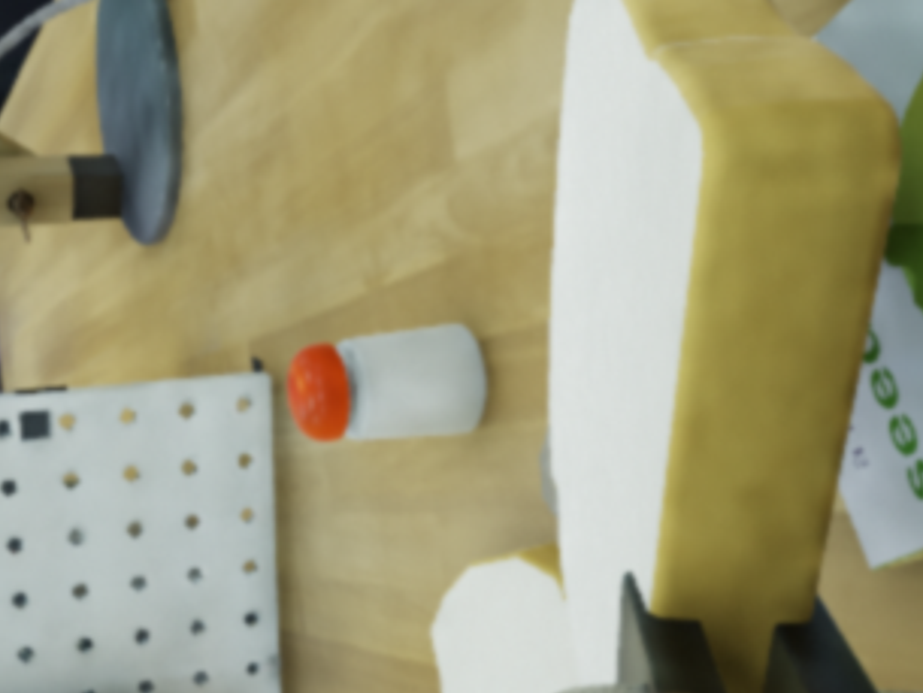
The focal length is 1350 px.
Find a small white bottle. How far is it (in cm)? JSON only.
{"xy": [388, 403], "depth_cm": 40.2}
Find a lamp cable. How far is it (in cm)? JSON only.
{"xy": [34, 22], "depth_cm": 66.3}
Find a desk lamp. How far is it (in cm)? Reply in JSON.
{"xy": [92, 183], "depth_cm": 73.5}
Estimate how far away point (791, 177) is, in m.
0.12
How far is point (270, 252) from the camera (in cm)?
57.8
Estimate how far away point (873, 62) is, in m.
0.23
